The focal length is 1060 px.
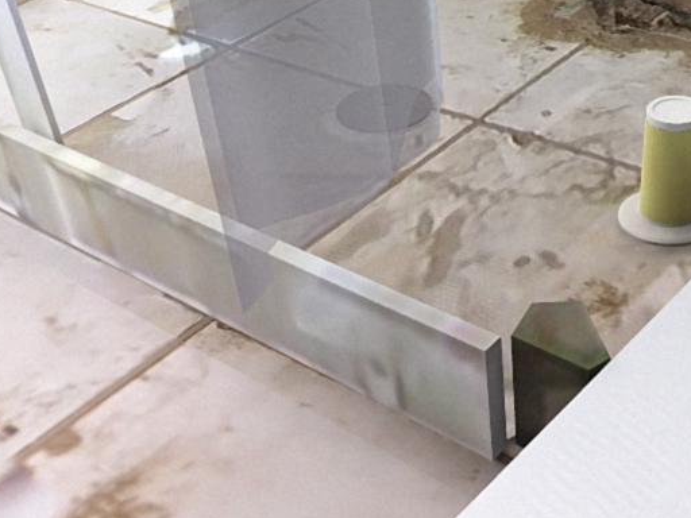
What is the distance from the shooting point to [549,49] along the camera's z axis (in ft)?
3.230

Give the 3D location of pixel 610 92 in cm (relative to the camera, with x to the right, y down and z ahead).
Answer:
(22.8, -14.3, 90.4)

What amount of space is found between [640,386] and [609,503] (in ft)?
0.250

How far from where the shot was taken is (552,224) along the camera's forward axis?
75.7cm

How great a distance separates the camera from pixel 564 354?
20.61 inches

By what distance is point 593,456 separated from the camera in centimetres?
46.9

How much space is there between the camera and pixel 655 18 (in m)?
0.998

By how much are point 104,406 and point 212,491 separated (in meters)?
0.109

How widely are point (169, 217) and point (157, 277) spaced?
2.82 inches

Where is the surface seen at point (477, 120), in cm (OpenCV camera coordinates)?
(11.1, -11.6, 89.3)

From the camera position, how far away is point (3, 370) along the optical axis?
707 millimetres

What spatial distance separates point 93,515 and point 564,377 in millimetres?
269

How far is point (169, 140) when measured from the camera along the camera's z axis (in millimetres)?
931

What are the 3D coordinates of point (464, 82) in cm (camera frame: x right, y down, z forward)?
(10.7, -15.7, 95.1)

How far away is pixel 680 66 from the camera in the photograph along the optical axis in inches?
36.45

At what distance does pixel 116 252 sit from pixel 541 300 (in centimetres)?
30.3

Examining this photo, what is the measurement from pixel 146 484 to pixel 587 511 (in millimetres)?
270

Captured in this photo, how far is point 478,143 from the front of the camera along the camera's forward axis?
86.3cm
